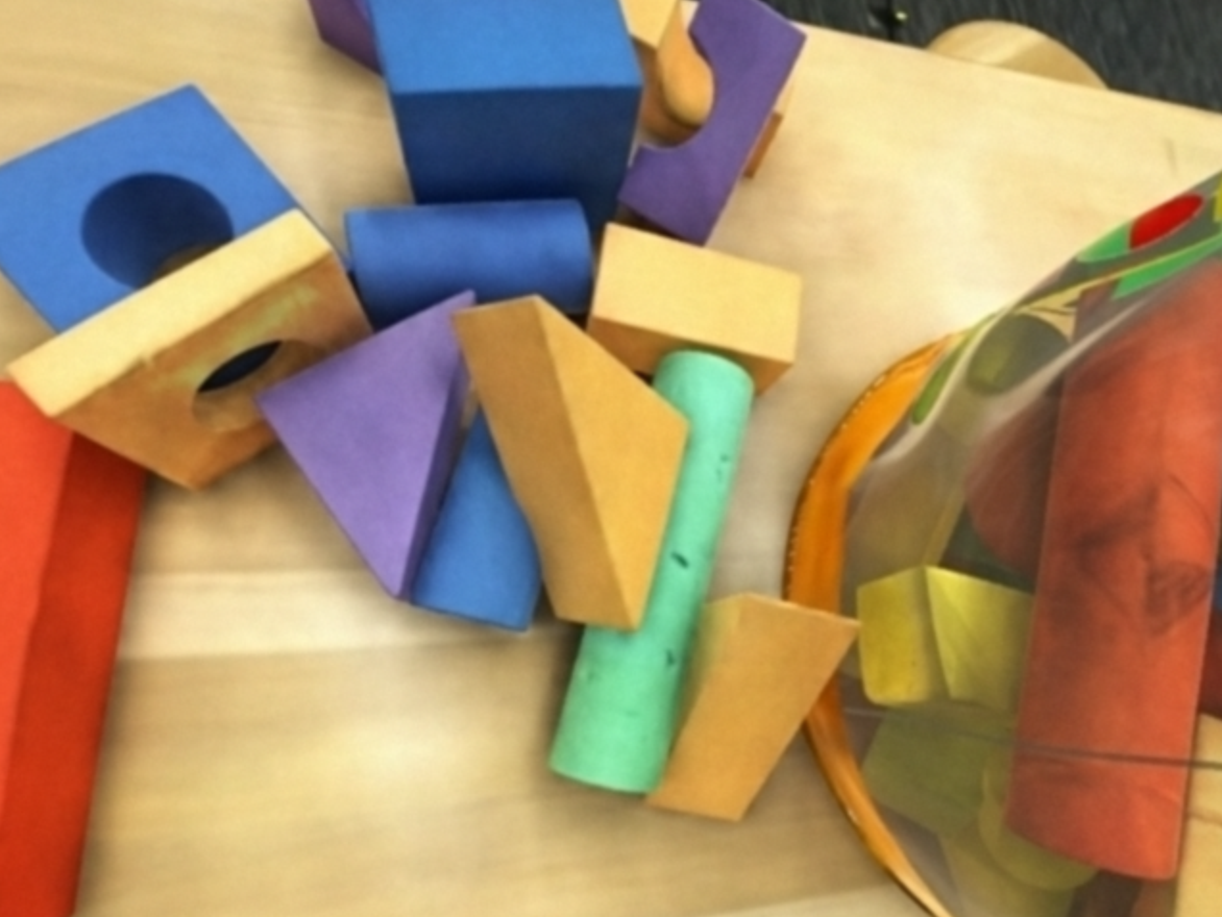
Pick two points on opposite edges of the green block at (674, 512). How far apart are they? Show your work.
Physical span ≈ 15.0 cm
Endpoints: (600, 786), (717, 357)
Apparent span = √((717 − 600)² + (786 − 357)²) = 445 px
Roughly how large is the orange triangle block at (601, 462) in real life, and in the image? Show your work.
Physical span ≈ 9.3 cm
Endpoints: (544, 300), (648, 593)
Apparent span = √((648 − 544)² + (593 − 300)²) = 311 px
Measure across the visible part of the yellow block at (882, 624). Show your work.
Physical span ≈ 3.7 cm
Endpoints: (878, 581), (891, 697)
Apparent span = √((891 − 878)² + (697 − 581)²) = 117 px
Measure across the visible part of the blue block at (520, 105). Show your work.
Physical span ≈ 7.4 cm
Endpoints: (390, 105), (639, 105)
Apparent span = 639 − 390 = 249 px
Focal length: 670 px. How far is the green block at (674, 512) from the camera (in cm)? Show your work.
Depth = focal length × physical span / apparent span = 670 × 15.0 / 445 = 22.6 cm
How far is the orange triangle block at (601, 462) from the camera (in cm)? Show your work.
Depth = focal length × physical span / apparent span = 670 × 9.3 / 311 = 20.0 cm
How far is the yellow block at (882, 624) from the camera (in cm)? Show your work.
Depth = focal length × physical span / apparent span = 670 × 3.7 / 117 = 21.2 cm
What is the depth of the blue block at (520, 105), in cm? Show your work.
Depth = focal length × physical span / apparent span = 670 × 7.4 / 249 = 19.9 cm
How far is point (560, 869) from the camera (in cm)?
23.4
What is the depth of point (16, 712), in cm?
17.0
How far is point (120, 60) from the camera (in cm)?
23.8
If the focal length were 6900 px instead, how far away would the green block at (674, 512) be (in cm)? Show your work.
Depth = focal length × physical span / apparent span = 6900 × 15.0 / 445 = 232.6 cm
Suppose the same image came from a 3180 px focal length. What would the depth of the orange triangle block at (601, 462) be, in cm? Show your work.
Depth = focal length × physical span / apparent span = 3180 × 9.3 / 311 = 95.1 cm
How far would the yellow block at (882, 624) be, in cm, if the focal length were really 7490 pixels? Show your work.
Depth = focal length × physical span / apparent span = 7490 × 3.7 / 117 = 236.9 cm
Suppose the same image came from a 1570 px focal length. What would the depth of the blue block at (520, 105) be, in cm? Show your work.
Depth = focal length × physical span / apparent span = 1570 × 7.4 / 249 = 46.7 cm
